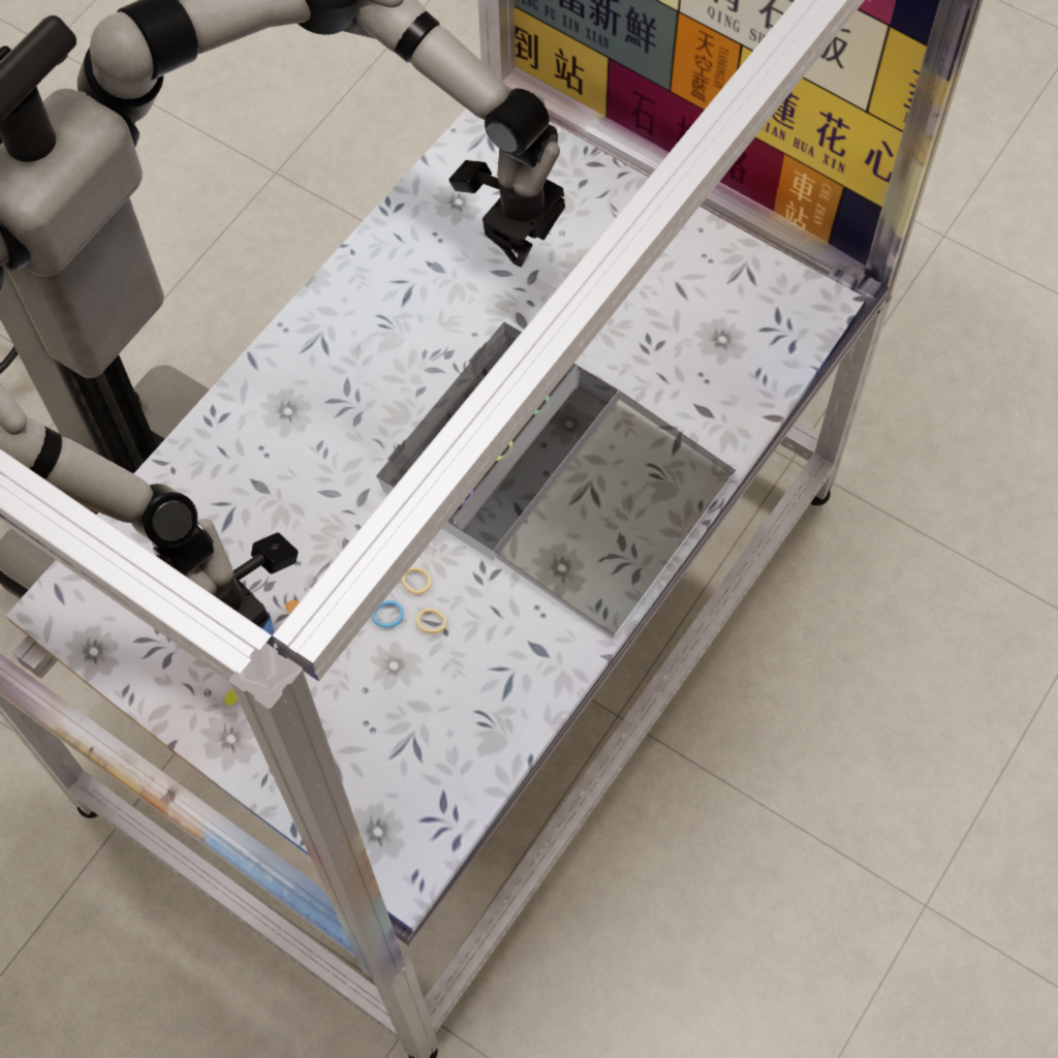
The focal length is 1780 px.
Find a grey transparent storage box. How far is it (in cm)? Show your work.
Location: (560, 509)
Endpoints: (524, 452), (671, 559)
Size in pixels = √((671 - 524)² + (559 - 452)²) = 182 px
Real size ≈ 25.5 cm
Distance from the camera = focal length · real size / size in pixels = 1780 · 25.5 / 182 = 249.4 cm
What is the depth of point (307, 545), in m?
2.395
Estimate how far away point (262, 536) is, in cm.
240.1
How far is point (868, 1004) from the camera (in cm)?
285.7
